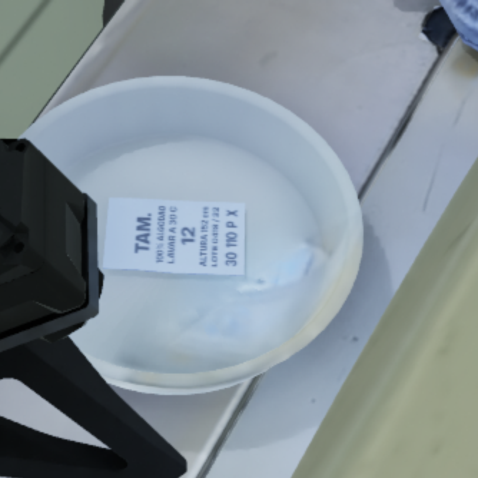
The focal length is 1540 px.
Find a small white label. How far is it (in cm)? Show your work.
Position in the image: (132, 228)
Edges: (106, 233), (244, 239)
Size in the image = sqrt((244 - 106)^2 + (239 - 233)^2) = 138 px
Actual size: about 4.1 cm
Distance from the camera = focal length * actual size / size in the image = 1540 * 4.1 / 138 = 45.8 cm
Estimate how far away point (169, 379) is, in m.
0.42
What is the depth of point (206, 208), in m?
0.47
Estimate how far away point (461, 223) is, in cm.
23.9
